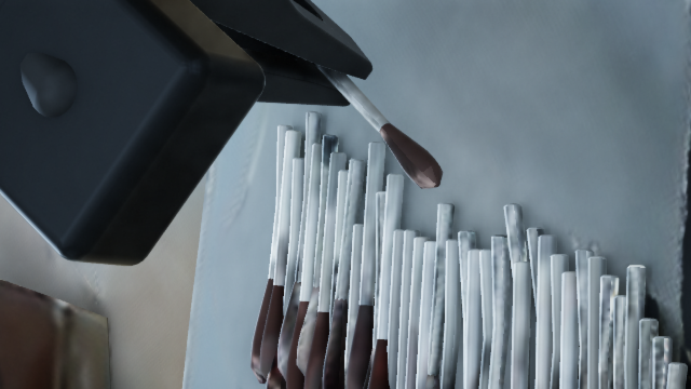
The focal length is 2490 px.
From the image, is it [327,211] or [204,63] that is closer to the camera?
[204,63]

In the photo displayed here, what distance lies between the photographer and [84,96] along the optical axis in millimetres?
400

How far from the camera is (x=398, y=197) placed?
21.55 inches

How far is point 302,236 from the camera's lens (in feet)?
1.896

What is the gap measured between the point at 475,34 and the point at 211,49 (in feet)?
0.479

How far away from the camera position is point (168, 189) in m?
0.407

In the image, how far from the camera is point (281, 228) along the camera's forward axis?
0.582 metres

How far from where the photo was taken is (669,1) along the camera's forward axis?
1.582ft

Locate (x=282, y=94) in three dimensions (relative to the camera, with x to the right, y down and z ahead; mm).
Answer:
(-13, -21, 516)

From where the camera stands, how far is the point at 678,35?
0.479m

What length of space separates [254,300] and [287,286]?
1.6 cm

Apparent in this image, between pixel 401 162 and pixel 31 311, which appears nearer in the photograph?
pixel 401 162

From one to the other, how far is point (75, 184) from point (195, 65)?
0.094 feet

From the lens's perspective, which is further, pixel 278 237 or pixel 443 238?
pixel 278 237

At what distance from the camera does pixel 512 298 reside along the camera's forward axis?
1.685 feet

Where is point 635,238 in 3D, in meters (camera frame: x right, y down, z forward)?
(0.056, 0.009, 0.484)
